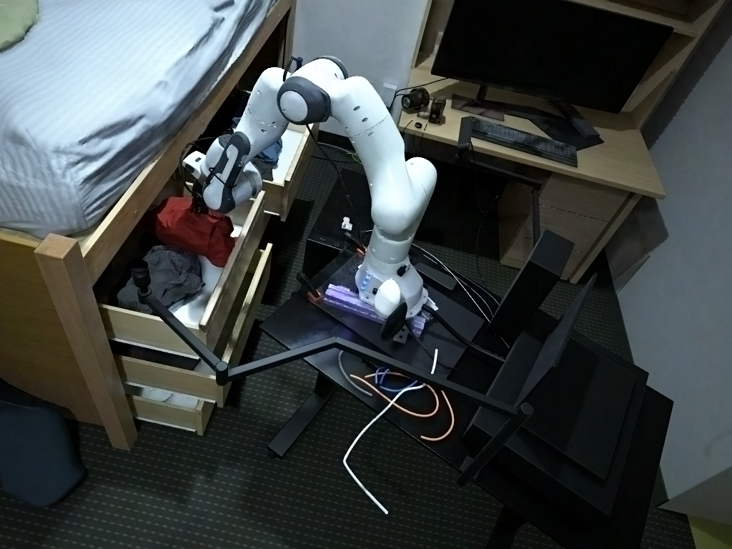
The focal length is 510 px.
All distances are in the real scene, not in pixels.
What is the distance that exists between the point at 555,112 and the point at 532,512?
6.628 feet

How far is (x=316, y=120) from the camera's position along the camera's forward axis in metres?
1.128

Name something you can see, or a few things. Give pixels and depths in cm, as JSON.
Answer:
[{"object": "keyboard", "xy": [499, 133], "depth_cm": 228.2}, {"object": "screen", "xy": [575, 41], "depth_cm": 219.8}, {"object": "laptop", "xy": [595, 386], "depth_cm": 135.2}]

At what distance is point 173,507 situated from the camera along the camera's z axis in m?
1.744

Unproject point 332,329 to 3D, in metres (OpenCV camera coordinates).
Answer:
(-0.095, 0.156, 1.452)

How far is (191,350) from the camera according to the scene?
149.4 centimetres

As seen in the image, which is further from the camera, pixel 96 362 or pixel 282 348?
pixel 282 348

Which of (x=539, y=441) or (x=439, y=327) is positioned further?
(x=439, y=327)

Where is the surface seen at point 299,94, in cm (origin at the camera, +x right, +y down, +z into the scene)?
(-14.0, -38.3, 108.1)

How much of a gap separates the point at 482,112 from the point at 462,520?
1767mm

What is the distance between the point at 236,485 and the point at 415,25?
7.892ft

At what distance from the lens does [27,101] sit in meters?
1.145

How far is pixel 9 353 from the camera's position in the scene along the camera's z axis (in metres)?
1.464

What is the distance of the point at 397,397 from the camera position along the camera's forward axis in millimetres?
1308

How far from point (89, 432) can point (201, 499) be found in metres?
0.486

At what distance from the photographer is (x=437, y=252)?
286.1 cm

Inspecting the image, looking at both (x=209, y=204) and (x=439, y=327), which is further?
(x=439, y=327)

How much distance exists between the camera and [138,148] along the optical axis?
4.449 feet
